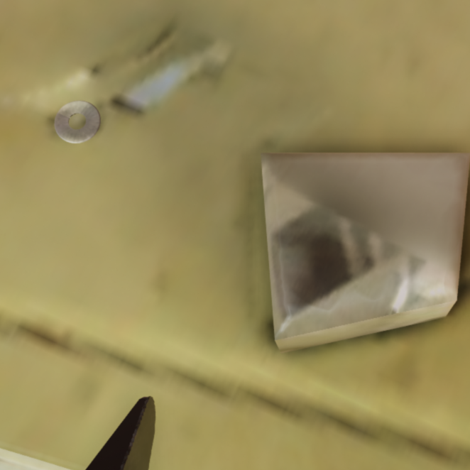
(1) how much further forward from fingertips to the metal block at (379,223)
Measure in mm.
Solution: 33 millimetres
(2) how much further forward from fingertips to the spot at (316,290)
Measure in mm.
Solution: 24 millimetres
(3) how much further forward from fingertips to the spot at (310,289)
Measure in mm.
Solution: 24 millimetres
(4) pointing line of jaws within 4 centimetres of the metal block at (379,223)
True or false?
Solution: True
